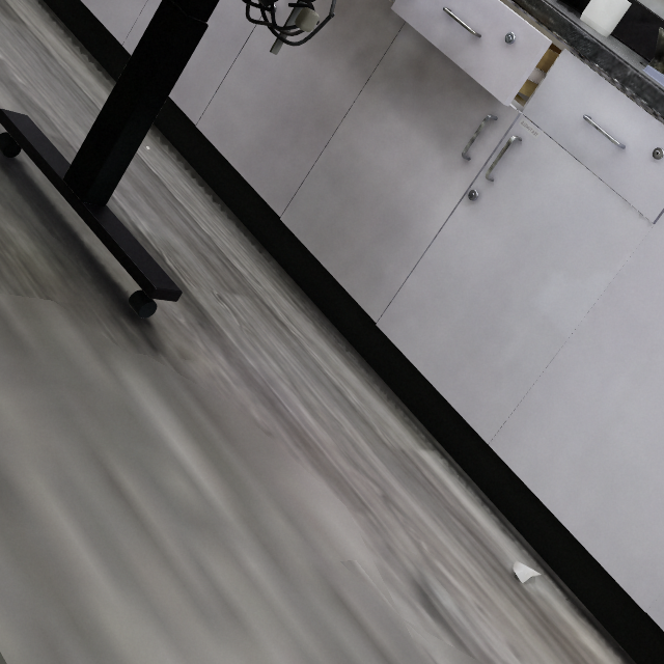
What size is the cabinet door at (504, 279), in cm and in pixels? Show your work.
Actual size: about 55.8 cm
Endpoints: (428, 380), (588, 169)
Apparent size = sqrt((588 - 428)^2 + (380 - 169)^2) = 265 px
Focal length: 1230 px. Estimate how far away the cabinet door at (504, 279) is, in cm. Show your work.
Distance = focal length * actual size / apparent size = 1230 * 55.8 / 265 = 259.0 cm
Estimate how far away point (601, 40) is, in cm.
249.5
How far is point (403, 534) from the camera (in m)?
2.23
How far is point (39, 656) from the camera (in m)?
1.44
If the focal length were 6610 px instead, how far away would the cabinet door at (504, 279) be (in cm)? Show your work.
Distance = focal length * actual size / apparent size = 6610 * 55.8 / 265 = 1391.8 cm
